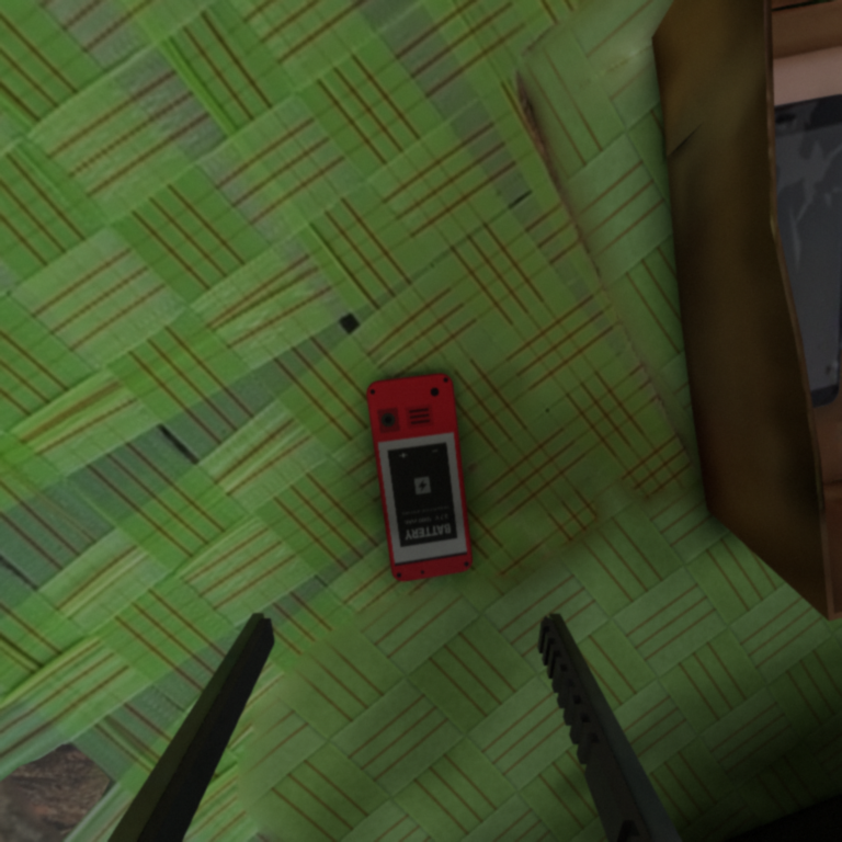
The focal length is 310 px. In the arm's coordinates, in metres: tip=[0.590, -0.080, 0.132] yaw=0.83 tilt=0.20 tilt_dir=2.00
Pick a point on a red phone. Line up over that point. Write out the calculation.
Red phone: at (401, 453)
Where the gripper would land: (402, 542)
Offset right in the picture ≈ 0.000 m
Offset up in the picture ≈ 0.049 m
Picture right, in the arm's axes = (cos(yaw), sin(yaw)) = (cos(0.83), sin(0.83)) = (0.675, 0.738)
Picture up, in the arm's axes = (-sin(yaw), cos(yaw)) = (-0.738, 0.675)
Move = offset right × picture right + offset up × picture up = 0.000 × (0.675, 0.738) + 0.049 × (-0.738, 0.675) = (-0.036, 0.033) m
Target = tip + move = (0.590, -0.080) + (-0.036, 0.033) = (0.554, -0.047) m
Length of the move = √((-0.036)² + 0.033²) = 0.049 m
Lined up already (within 0.02 m)? 0.049 ≥ 0.02, so no
